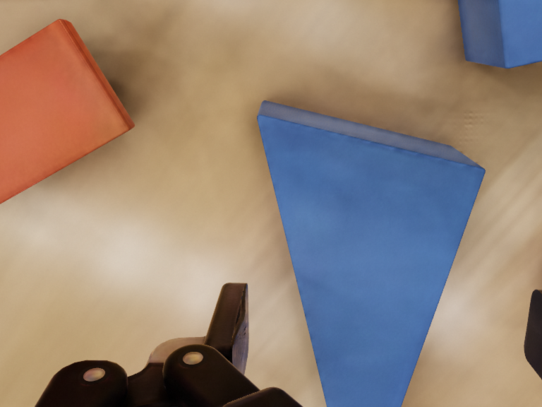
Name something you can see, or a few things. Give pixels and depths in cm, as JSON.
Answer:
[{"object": "blue triangular block", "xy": [352, 217], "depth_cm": 17.6}]

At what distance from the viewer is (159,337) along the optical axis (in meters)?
0.233

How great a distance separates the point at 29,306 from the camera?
0.230m

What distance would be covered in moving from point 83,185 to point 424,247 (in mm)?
130

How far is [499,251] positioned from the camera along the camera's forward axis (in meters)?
0.218

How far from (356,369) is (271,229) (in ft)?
0.203

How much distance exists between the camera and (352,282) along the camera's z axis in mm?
183

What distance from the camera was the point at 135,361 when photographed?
237 millimetres

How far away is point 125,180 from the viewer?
0.698ft

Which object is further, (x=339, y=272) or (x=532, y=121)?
(x=532, y=121)

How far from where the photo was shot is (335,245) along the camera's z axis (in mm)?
179

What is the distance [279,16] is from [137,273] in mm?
115

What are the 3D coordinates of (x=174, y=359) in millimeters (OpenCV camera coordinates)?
(-19, 31, 111)

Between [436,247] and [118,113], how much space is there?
10.9 cm

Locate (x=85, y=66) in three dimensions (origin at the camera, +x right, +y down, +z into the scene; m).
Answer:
(-0.053, -0.040, 0.159)

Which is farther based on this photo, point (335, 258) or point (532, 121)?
point (532, 121)

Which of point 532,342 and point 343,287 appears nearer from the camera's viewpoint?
point 532,342

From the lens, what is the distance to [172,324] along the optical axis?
9.11 inches
